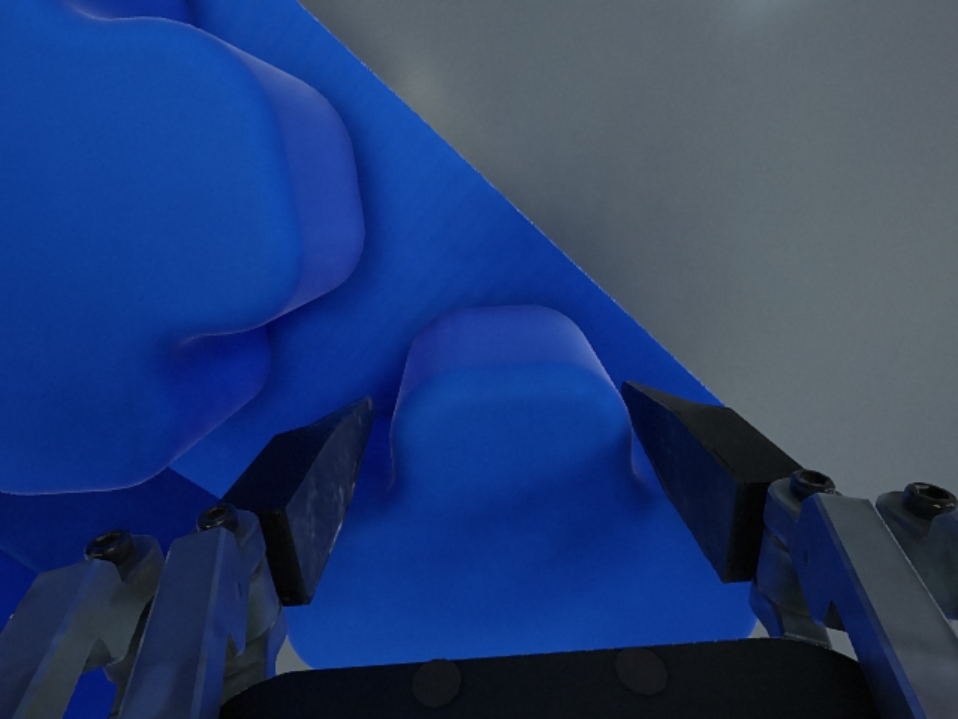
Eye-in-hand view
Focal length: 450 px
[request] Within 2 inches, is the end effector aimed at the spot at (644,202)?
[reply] No
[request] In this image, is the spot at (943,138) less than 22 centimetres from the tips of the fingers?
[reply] No
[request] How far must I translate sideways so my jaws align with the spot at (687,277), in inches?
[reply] My estimate is 5.2 inches right.
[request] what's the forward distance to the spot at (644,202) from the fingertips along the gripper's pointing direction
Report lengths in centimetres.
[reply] That'd be 17.0 centimetres.
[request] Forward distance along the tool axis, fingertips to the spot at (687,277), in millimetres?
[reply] The spot at (687,277) is 170 millimetres ahead.
